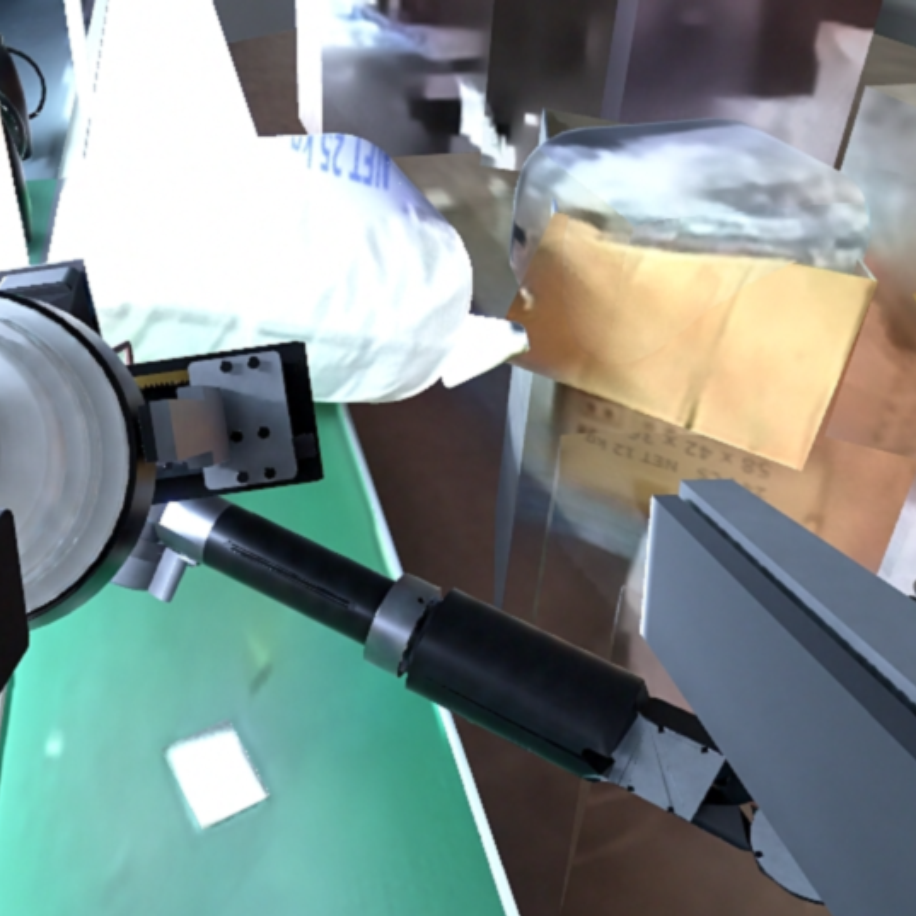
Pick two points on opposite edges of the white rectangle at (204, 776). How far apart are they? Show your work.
Actual span ≈ 5.1 cm
Endpoints: (182, 789), (246, 755)
Span in the image = √((246 − 182)² + (789 − 755)²) = 72 px
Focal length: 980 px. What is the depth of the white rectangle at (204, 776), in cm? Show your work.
Distance from the camera = focal length × actual span / span in the image = 980 × 5.1 / 72 = 69.4 cm
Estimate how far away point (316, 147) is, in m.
1.170
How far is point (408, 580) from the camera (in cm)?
46.1
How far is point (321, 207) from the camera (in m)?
0.999
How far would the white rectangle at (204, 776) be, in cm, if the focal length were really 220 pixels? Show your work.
Distance from the camera = focal length × actual span / span in the image = 220 × 5.1 / 72 = 15.6 cm
